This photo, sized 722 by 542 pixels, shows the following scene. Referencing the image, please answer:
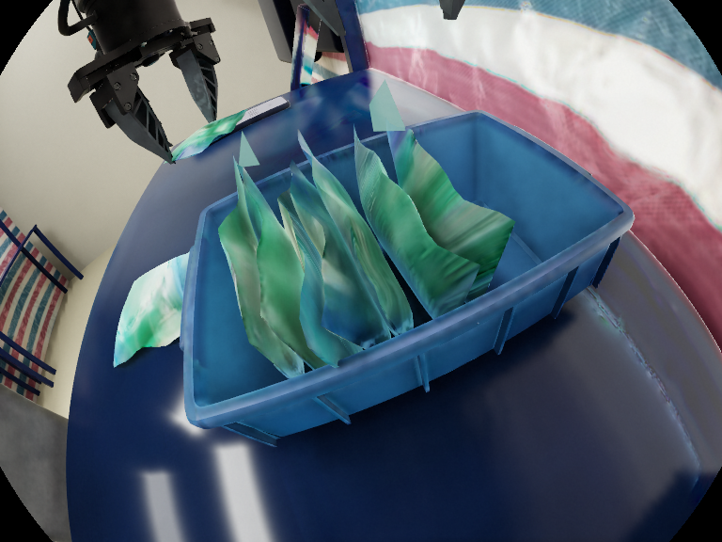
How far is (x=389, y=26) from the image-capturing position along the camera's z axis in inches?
12.00

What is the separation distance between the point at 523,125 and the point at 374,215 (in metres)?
0.174

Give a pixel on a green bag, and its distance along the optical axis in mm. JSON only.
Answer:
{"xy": [224, 124], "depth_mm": 190}

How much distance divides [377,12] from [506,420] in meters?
0.517

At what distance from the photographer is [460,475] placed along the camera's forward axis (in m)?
0.072

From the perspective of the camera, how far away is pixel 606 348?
3.20 inches

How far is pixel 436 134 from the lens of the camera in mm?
121

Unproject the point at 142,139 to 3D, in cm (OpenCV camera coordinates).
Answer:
(-16.0, -9.6, 14.8)

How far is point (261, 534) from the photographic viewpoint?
0.067 meters

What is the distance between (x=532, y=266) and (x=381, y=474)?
105 millimetres

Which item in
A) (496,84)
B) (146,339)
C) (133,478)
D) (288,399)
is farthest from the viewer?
(496,84)

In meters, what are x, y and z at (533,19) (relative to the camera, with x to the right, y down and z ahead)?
(0.122, -0.178, 0.116)

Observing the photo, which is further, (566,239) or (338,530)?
(566,239)

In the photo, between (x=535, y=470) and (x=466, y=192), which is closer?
(x=535, y=470)

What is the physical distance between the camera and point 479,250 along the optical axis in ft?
0.253

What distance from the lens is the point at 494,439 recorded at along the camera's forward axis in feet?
0.250

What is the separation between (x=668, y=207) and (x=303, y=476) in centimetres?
21.6

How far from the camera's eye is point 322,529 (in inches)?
2.64
